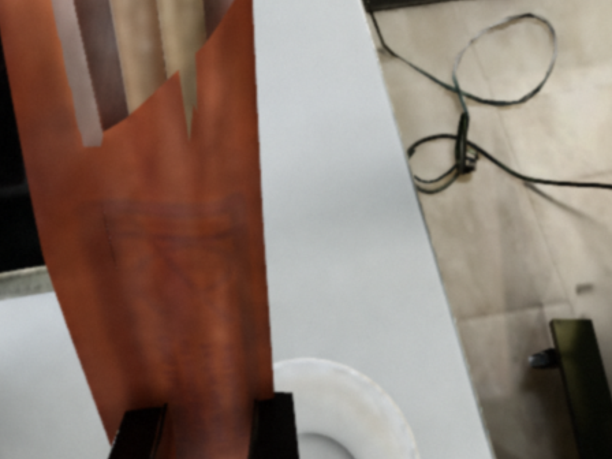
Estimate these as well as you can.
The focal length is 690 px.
1. If I'm looking through this camera, how far away is the red chopstick packet at pixel x=187, y=332?
A. 151 millimetres B. 71 millimetres C. 49 millimetres D. 104 millimetres
D.
2. Is it the case that the point at x=502, y=216 is closer to the camera than the point at x=171, y=47?
A. No B. Yes
A.
3. the point at x=461, y=305 or the point at x=191, y=103 nearer to camera
A. the point at x=191, y=103 B. the point at x=461, y=305
A.
4. the depth at the point at x=71, y=265?
A. 133 millimetres B. 93 millimetres C. 65 millimetres
B.
